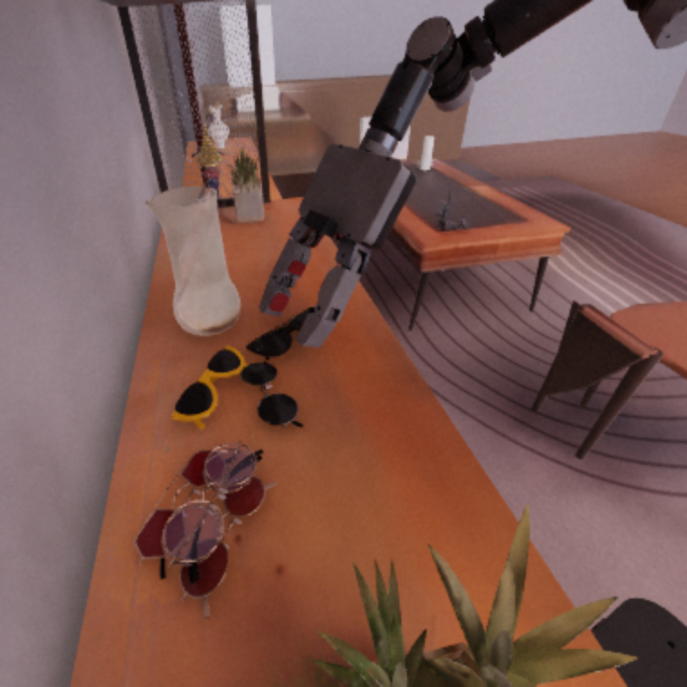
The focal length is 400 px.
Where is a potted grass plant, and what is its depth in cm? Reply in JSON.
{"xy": [248, 207], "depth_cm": 100.9}
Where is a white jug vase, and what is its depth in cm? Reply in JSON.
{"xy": [196, 257], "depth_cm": 55.8}
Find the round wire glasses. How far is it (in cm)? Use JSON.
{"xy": [185, 543], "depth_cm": 33.2}
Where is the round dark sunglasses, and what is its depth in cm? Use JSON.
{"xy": [268, 413], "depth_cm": 48.6}
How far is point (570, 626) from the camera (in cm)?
20.0
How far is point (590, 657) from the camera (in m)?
0.19
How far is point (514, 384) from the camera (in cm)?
164.8
